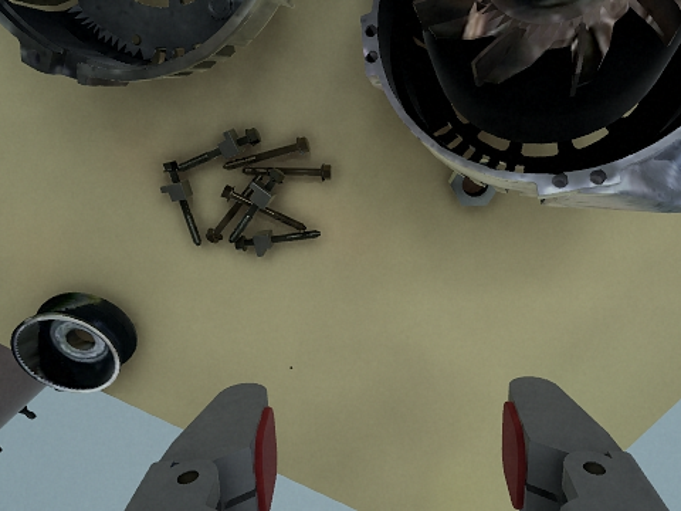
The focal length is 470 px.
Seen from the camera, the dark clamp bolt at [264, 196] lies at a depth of 25.9 cm.
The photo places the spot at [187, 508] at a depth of 12.5 cm.
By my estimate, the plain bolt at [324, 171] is 25.9 cm from the camera.
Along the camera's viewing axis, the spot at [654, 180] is 16.0 cm out.
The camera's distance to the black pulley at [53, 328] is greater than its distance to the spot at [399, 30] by 9.8 cm.
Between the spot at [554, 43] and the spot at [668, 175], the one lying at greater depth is the spot at [668, 175].
